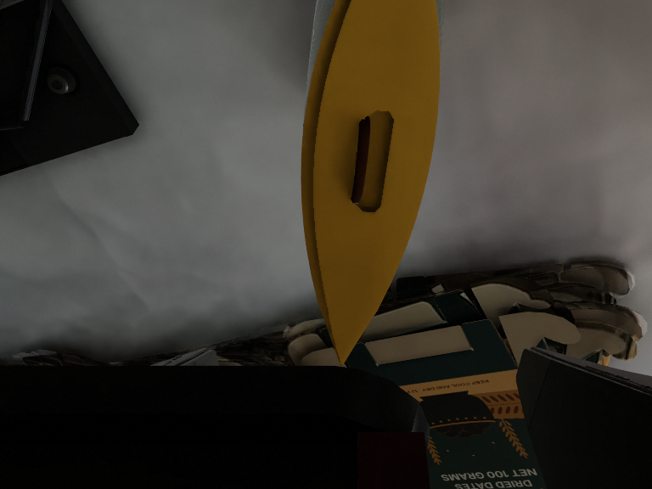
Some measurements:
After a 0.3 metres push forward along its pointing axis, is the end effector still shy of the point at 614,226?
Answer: No.
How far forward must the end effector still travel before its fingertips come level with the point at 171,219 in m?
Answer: 0.196 metres.
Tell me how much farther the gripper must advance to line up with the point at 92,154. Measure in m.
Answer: 0.197 metres.
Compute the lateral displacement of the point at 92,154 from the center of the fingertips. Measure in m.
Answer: 0.148 metres to the left.
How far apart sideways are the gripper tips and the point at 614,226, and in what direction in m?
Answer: 0.146 metres to the right.
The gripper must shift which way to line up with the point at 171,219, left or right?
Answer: Left.
